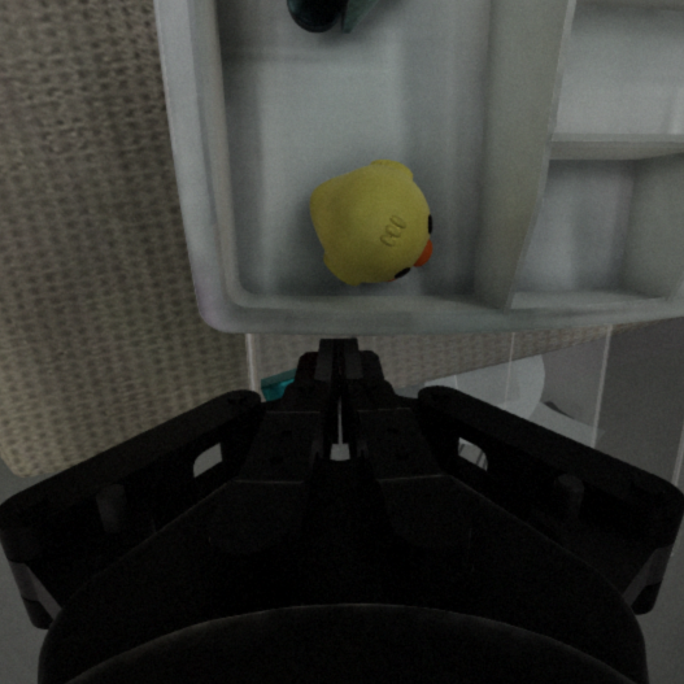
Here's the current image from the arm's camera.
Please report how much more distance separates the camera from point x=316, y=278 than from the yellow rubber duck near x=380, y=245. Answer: 3.3 centimetres
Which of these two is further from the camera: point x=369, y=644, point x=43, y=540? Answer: point x=43, y=540
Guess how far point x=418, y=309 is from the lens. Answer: 13.6 centimetres
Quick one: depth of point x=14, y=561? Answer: 7.8 centimetres
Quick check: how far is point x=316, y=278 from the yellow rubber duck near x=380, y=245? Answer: 3.8 centimetres
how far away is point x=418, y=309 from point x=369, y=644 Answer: 11.3 centimetres
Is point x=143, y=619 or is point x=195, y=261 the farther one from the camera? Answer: point x=195, y=261
